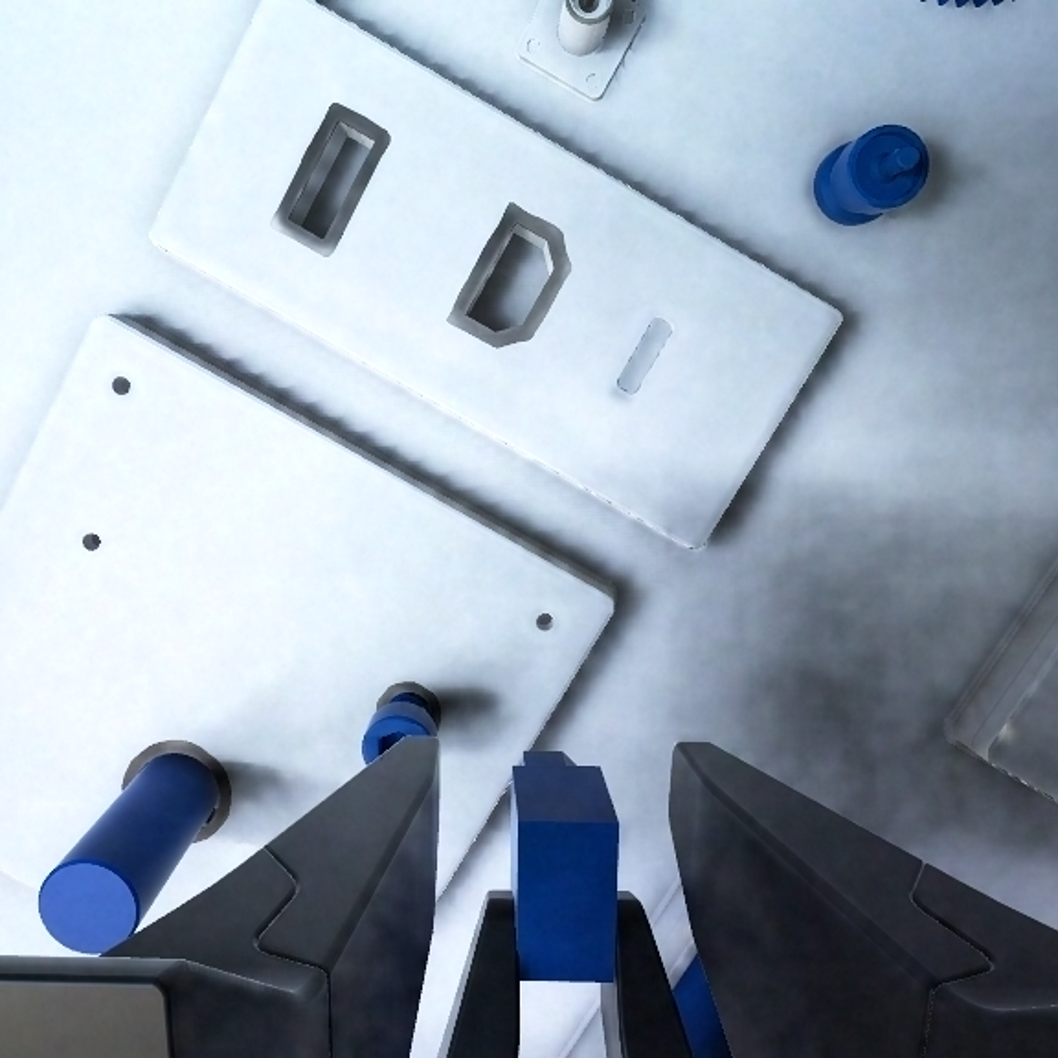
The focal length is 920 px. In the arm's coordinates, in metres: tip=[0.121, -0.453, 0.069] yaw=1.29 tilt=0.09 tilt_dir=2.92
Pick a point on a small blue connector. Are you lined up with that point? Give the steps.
Small blue connector: at (902, 171)
Spot straight below the gripper: (527, 633)
Offset right in the image ~ 0.061 m
Offset up in the image ~ 0.083 m
Image right, in the arm's axes = (cos(yaw), sin(yaw)) = (cos(1.29), sin(1.29)) = (0.277, 0.961)
Image up, in the arm's axes = (-sin(yaw), cos(yaw)) = (-0.961, 0.277)
Move = offset right * image right + offset up * image up = 0.061 * (0.277, 0.961) + 0.083 * (-0.961, 0.277) = (-0.063, 0.082) m
New position = tip + move = (0.121, -0.453) + (-0.063, 0.082) = (0.058, -0.371) m
Distance to move = sqrt((-0.063)**2 + 0.082**2) = 0.103 m
Lined up (within 0.02 m)? 0.103 >= 0.02, so no
